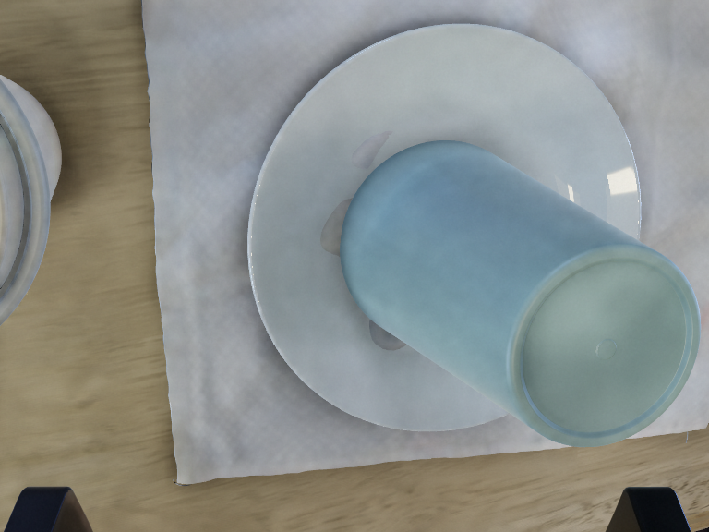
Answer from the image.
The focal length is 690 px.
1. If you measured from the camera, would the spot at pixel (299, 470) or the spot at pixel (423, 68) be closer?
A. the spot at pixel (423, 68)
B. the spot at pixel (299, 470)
A
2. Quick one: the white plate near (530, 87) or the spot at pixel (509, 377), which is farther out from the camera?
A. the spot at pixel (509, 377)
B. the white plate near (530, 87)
B
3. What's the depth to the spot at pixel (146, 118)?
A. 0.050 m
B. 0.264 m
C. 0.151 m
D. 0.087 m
B
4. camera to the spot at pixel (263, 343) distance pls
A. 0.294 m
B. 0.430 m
A
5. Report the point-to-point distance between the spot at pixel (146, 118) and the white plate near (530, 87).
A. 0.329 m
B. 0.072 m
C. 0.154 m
C
